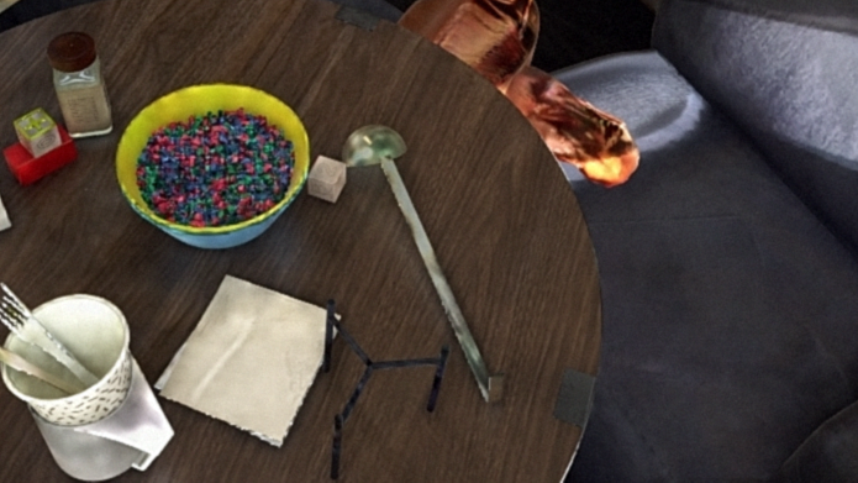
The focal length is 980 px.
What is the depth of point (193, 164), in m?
0.940
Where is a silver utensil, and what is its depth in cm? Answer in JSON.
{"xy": [382, 145], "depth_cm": 95.2}
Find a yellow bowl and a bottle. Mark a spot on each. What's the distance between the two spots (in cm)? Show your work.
Yellow bowl: pixel (254, 100), depth ≈ 96.2 cm
Bottle: pixel (77, 108), depth ≈ 96.8 cm
Gap across the image ≈ 17.7 cm
Depth gap = 96.8 - 96.2 = 0.6 cm
Distance = sqrt(gap across the image^2 + depth gap^2) = sqrt(17.7^2 + 0.6^2) = 17.7 cm
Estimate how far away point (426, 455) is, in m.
0.805
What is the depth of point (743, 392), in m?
1.571
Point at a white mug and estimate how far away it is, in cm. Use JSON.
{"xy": [137, 441], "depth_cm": 71.1}
